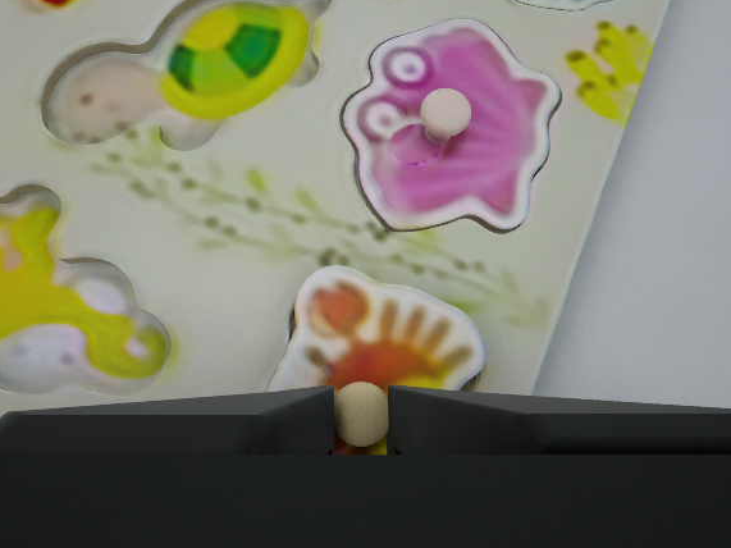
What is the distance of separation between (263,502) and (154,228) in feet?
0.370

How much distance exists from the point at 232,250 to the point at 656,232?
10.7 cm

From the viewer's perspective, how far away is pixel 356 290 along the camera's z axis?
0.126 meters

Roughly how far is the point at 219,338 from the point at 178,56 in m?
0.079

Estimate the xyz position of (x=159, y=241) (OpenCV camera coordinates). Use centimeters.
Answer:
(-4.8, -0.8, 12.9)

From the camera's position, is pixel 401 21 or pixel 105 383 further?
pixel 401 21

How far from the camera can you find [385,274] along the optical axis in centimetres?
13.1

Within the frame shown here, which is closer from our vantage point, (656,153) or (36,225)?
(36,225)

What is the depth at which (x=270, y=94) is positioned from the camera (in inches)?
5.81

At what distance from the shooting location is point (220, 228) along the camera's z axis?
0.131 metres

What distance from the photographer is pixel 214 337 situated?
12.4cm

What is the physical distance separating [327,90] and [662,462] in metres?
0.130

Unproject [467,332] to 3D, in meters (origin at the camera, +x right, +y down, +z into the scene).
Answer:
(0.022, 0.013, 0.124)

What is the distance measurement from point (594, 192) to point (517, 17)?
0.055 metres

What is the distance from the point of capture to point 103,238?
0.128 meters

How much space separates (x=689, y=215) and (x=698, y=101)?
0.119ft

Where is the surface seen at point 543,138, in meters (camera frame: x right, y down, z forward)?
(0.045, -0.034, 0.145)

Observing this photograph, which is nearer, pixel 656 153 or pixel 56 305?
pixel 56 305

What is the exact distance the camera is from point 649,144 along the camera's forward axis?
0.156m

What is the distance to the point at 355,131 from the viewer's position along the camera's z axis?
14.2 cm

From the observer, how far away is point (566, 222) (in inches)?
5.46
